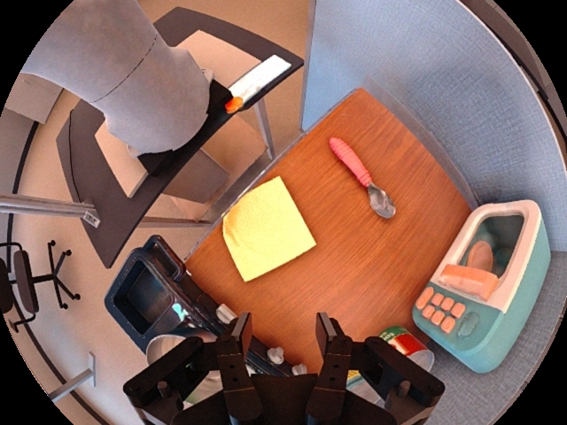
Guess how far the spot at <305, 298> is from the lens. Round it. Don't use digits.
twenty-six centimetres

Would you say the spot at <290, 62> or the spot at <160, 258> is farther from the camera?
the spot at <290, 62>

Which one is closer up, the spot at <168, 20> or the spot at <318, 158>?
the spot at <318, 158>

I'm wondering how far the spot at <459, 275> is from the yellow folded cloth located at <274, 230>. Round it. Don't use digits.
twenty-five centimetres

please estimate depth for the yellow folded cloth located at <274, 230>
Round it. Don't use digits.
twenty-six centimetres

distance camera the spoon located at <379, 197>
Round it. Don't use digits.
twenty-seven centimetres

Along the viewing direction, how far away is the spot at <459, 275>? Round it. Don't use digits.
nineteen centimetres

